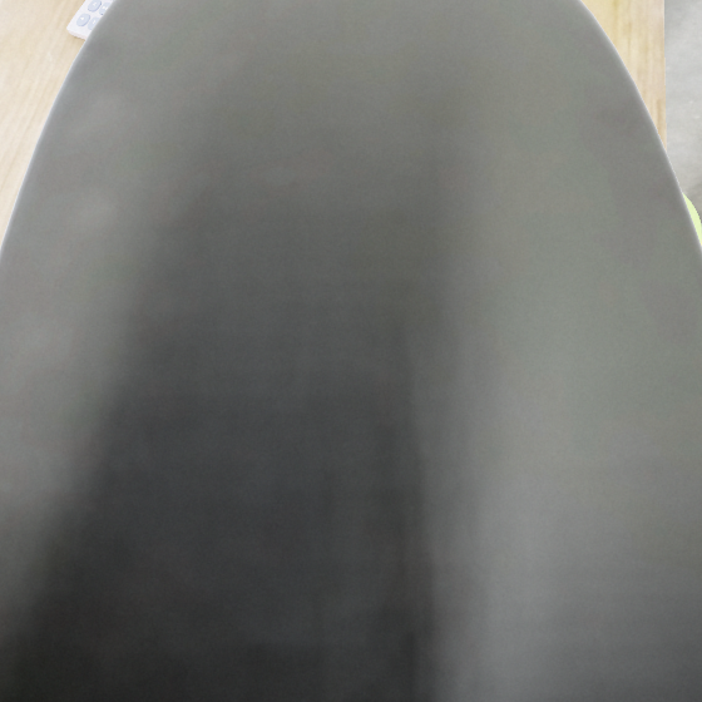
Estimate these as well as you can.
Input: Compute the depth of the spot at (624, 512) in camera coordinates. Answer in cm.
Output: Close to 4.0 centimeters.
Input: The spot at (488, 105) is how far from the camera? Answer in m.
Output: The camera is 0.055 meters from the spot at (488, 105).
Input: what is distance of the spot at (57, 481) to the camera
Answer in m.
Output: Estimated at 0.043 meters.
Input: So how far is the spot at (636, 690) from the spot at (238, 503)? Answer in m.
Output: About 0.027 meters apart.
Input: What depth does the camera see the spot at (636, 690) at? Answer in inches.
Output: It's roughly 1.4 inches from the lens.
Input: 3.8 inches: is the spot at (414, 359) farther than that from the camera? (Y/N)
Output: N
